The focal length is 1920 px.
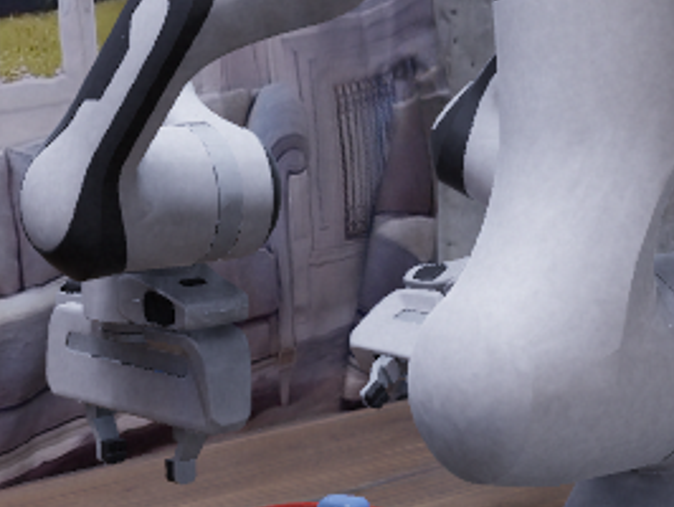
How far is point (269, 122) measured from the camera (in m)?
2.239

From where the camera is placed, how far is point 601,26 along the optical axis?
94.8 centimetres

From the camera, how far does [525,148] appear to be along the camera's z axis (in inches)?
38.14

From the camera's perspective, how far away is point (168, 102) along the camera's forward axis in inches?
47.65

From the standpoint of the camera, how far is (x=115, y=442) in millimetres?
1469

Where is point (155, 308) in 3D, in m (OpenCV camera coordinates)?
(-0.129, 0.039, 1.367)

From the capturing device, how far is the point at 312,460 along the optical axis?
2.147 meters

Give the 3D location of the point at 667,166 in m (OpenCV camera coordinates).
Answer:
(0.164, -0.043, 0.954)

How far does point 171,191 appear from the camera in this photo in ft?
4.183

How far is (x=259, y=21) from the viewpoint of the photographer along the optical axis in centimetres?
118.0

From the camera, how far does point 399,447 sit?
7.229ft
